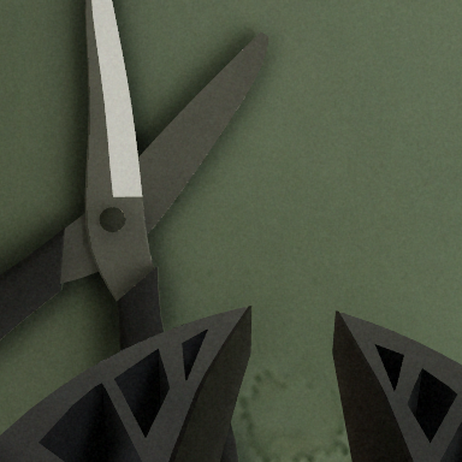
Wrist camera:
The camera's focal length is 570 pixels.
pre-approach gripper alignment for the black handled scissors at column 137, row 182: left by 49mm and up by 20mm
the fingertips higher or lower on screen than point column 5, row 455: higher
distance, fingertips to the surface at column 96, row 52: 116mm
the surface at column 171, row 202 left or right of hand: left
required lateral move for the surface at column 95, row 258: left
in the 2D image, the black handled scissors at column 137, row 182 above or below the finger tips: above
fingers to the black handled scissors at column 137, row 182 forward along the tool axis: 70mm
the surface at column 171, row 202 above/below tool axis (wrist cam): up by 13mm
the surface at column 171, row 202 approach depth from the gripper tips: 69mm
